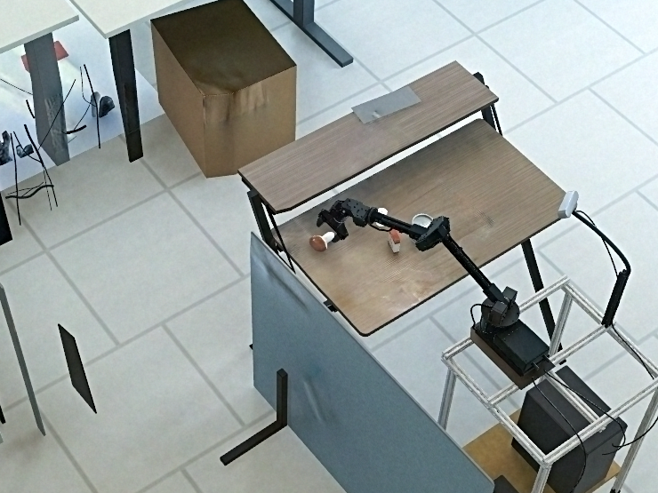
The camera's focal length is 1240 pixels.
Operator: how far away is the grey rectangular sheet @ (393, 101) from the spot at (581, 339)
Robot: 91 cm
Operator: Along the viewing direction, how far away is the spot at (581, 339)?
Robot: 332 cm
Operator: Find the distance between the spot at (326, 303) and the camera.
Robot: 411 cm
